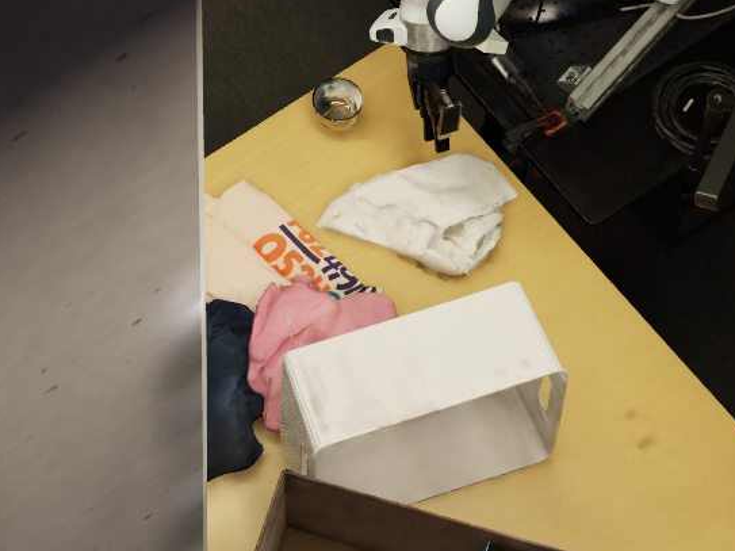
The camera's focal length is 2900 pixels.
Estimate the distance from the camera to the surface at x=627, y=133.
Roughly 4.56 m.
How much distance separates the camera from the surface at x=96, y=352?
Roughly 2.80 m.
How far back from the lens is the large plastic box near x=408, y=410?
Roughly 4.02 m.
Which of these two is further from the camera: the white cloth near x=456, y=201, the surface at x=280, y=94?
The surface at x=280, y=94.
